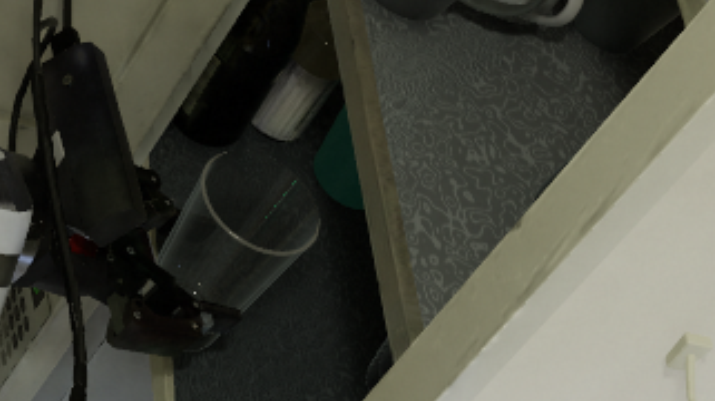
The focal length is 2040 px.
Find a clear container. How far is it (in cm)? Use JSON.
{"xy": [261, 206], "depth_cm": 139.8}
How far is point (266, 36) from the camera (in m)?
1.515
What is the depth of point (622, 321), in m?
1.042
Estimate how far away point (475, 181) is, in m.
1.266
